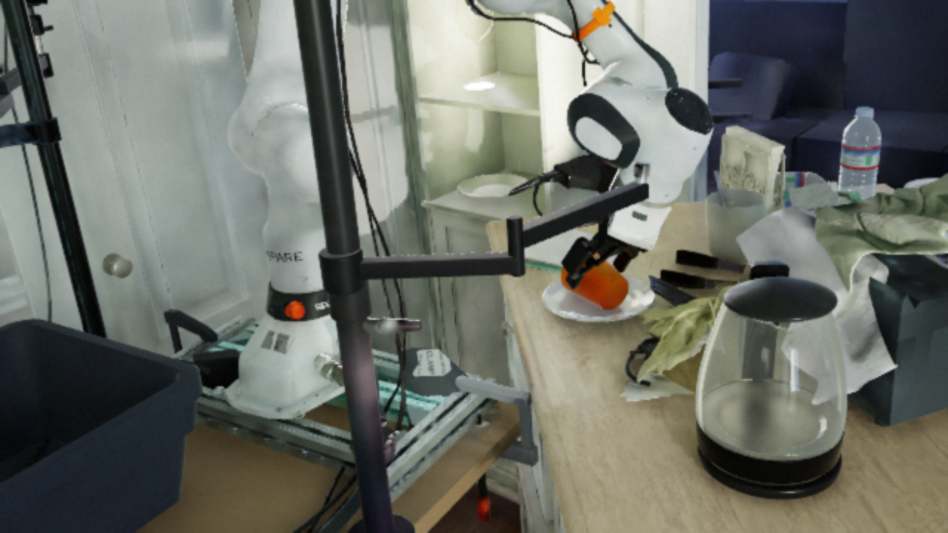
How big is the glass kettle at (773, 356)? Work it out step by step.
True span ≈ 23.6 cm
Opposite edges: (767, 485), (778, 260)
Span in pixels = √((778 - 767)² + (485 - 260)²) = 225 px
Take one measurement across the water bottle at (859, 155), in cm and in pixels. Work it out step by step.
True span ≈ 6.4 cm
Opposite edges: (841, 154), (879, 158)
Span in pixels = √((879 - 841)² + (158 - 154)²) = 38 px
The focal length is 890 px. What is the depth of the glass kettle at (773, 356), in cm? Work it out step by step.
Distance = focal length × true span / span in pixels = 890 × 23.6 / 225 = 93.4 cm
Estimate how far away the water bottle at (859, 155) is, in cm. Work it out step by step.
Distance = focal length × true span / span in pixels = 890 × 6.4 / 38 = 149.9 cm
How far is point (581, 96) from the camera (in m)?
1.14
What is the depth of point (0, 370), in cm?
122.6
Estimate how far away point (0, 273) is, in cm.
157.7
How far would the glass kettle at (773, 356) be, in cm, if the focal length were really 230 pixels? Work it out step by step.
Distance = focal length × true span / span in pixels = 230 × 23.6 / 225 = 24.1 cm
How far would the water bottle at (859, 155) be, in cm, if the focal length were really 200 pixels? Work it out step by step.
Distance = focal length × true span / span in pixels = 200 × 6.4 / 38 = 33.7 cm
